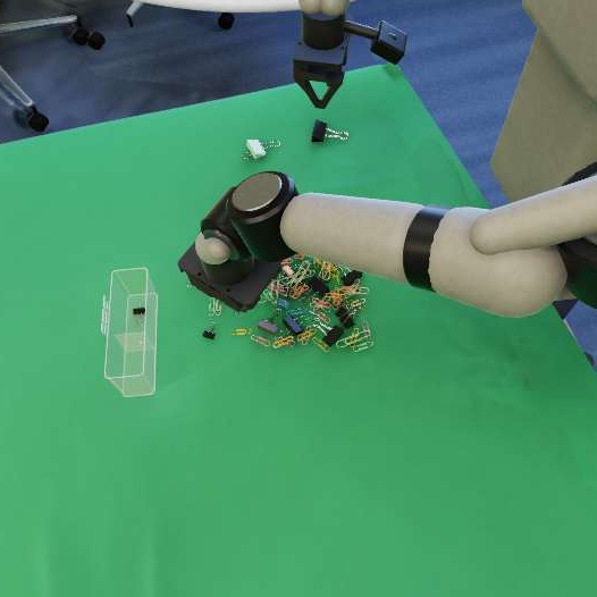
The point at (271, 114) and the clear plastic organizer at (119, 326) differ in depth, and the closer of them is the clear plastic organizer at (119, 326).
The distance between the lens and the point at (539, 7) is 26.1 inches.
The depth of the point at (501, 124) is 77.7 inches.
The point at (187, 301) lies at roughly 33.2 inches from the camera.
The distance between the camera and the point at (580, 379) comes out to 30.4 inches.
